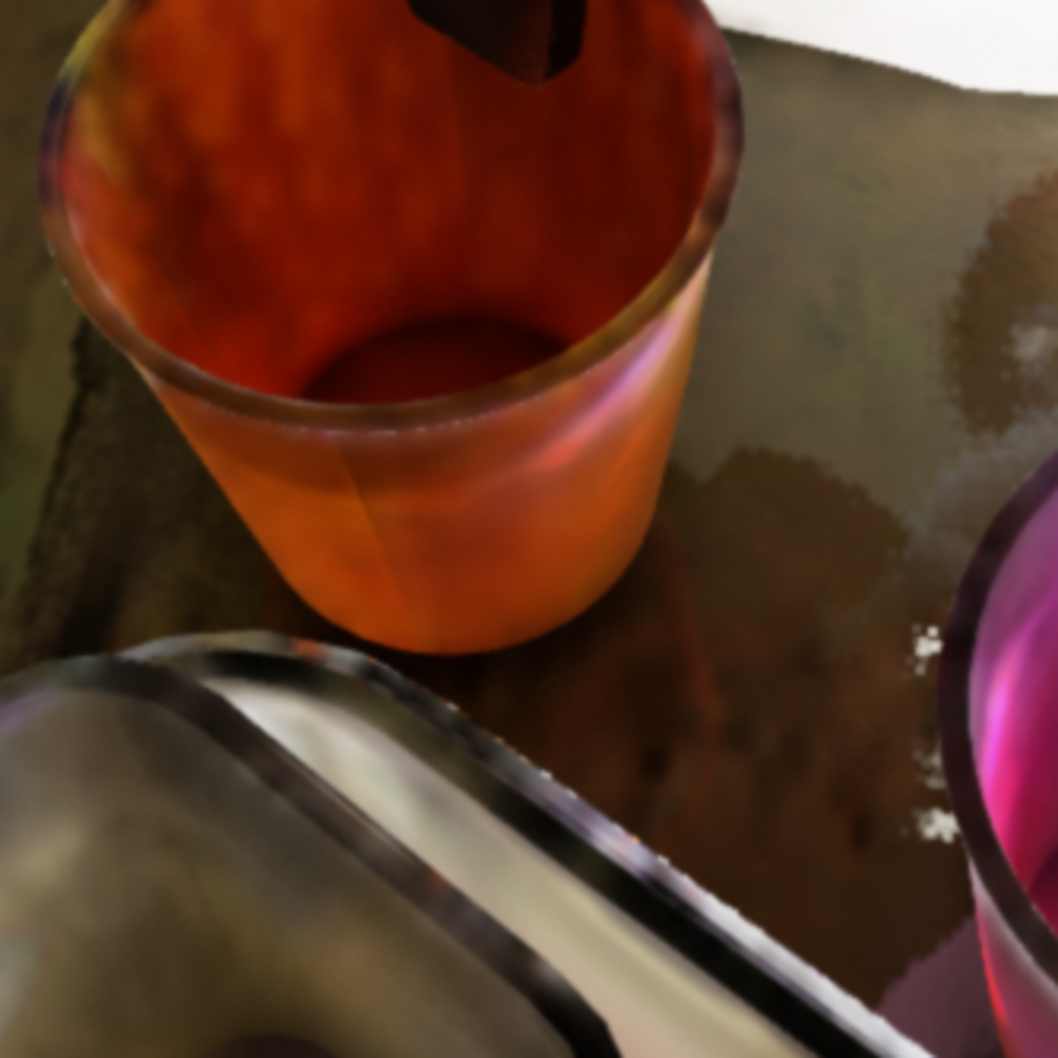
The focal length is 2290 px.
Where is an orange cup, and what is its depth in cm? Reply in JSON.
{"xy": [296, 156], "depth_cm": 31.1}
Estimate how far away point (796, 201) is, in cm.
35.0
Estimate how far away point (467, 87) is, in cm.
30.4
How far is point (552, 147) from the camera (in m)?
0.31
